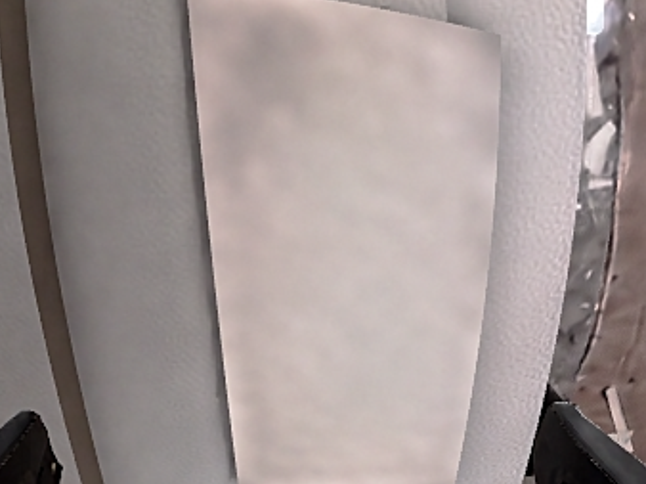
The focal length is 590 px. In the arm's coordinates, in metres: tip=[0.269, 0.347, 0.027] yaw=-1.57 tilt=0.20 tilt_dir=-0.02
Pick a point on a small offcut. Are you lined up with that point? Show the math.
Small offcut: pixel (388, 111)
Going straight down, the gripper lands at: (290, 298)
Offset right in the picture ≈ 0.024 m
Offset up in the picture ≈ 0.048 m
Picture right, in the arm's axes = (cos(yaw), sin(yaw)) = (cos(-1.57), sin(-1.57)) = (0.001, -1.000)
Picture up, in the arm's axes = (-sin(yaw), cos(yaw)) = (1.000, 0.001)
Move = offset right · picture right + offset up · picture up = 0.024 · (0.001, -1.000) + 0.048 · (1.000, 0.001) = (0.048, -0.024) m
New position = tip + move = (0.269, 0.347) + (0.048, -0.024) = (0.317, 0.323) m
Distance to move = √(0.048² + (-0.024)²) = 0.054 m
Lined up (within 0.02 m)? 0.054 ≥ 0.02, so no
